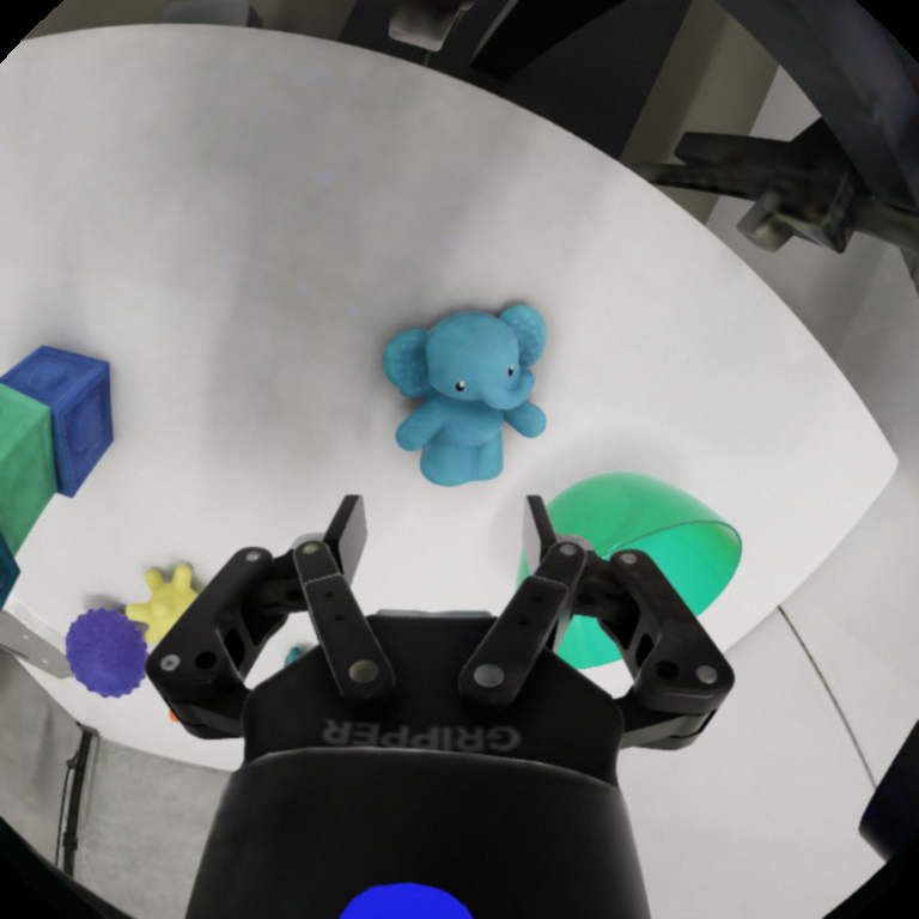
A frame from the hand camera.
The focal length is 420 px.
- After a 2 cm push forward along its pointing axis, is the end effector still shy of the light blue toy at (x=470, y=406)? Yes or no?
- yes
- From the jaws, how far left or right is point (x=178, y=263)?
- 12 cm left
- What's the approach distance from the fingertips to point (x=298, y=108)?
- approximately 1 cm
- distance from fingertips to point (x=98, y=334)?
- approximately 20 cm
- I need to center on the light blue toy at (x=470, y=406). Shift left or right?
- right
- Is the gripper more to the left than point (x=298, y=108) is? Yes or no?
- no
